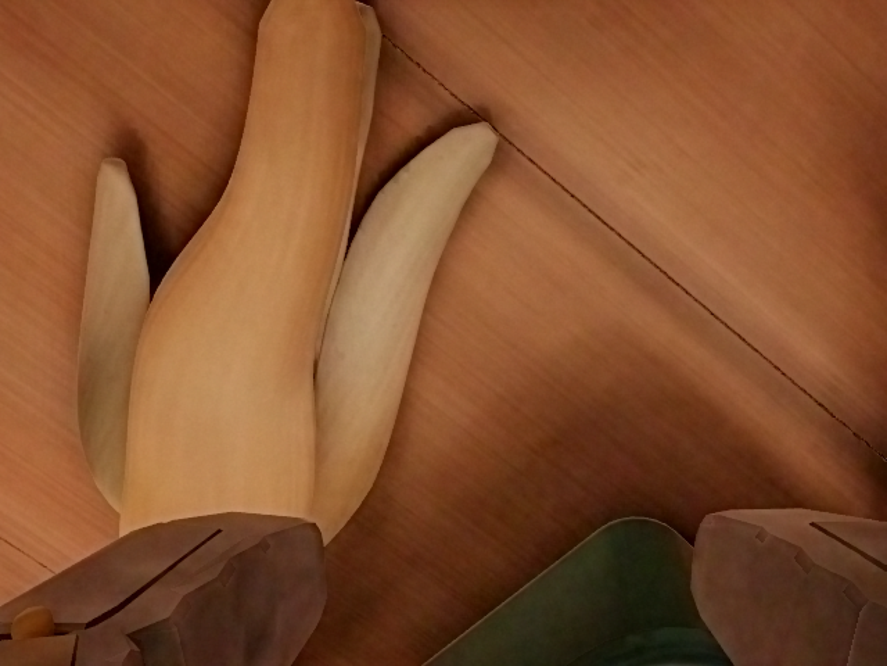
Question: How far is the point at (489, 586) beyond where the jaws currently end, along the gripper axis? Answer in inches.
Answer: roughly 3.9 inches

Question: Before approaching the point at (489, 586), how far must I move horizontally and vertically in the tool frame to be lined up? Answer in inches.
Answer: right by 0.1 inches; down by 4.0 inches

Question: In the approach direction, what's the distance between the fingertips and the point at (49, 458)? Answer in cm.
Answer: roughly 10.9 centimeters

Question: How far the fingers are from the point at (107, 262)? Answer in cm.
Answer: roughly 12.4 centimeters

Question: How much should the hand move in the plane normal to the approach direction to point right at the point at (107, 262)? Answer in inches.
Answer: left by 2.9 inches; down by 0.7 inches

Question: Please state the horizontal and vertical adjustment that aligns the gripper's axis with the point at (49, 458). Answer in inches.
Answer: left by 3.9 inches; down by 2.8 inches

